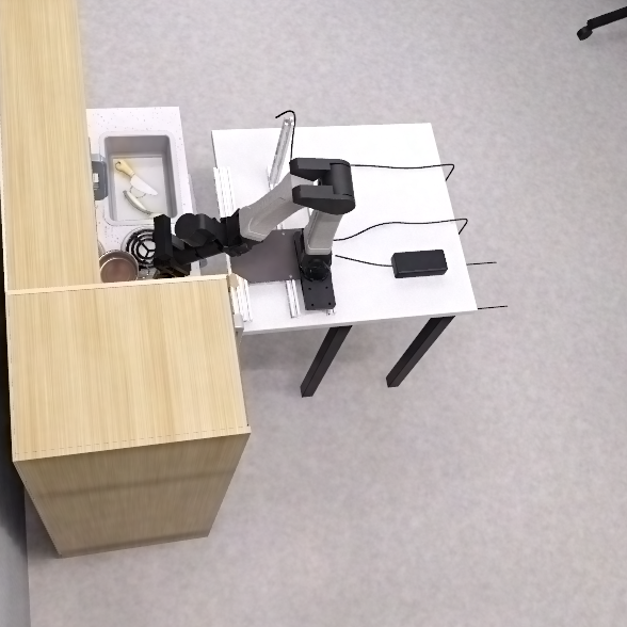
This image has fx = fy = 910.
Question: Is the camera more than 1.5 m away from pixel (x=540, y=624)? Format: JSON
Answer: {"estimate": true}

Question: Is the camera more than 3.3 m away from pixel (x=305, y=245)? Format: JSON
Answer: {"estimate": false}

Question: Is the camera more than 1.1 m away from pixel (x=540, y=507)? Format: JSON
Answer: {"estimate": true}

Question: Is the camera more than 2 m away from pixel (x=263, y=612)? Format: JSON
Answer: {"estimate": true}

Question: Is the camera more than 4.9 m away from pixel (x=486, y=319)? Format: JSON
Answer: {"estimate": false}

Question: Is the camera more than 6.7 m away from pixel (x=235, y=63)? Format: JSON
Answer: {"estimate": false}

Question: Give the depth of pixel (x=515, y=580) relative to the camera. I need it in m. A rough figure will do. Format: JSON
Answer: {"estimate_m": 2.6}

